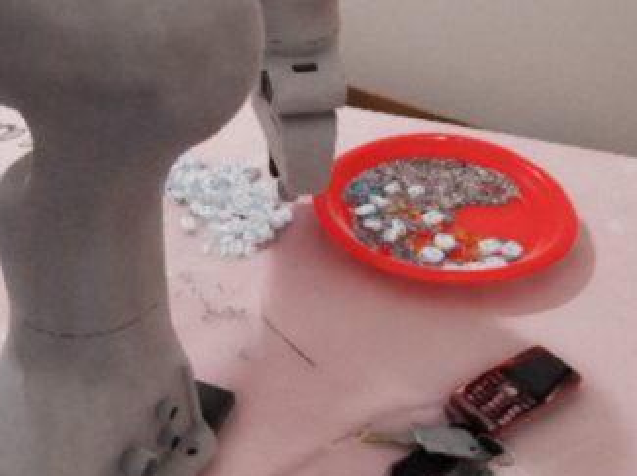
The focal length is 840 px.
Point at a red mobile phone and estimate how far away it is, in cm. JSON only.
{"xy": [543, 379], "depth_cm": 69.1}
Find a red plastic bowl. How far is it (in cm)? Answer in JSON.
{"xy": [532, 210], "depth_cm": 89.0}
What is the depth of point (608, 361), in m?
0.728
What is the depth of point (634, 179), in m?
0.942
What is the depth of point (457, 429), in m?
0.655
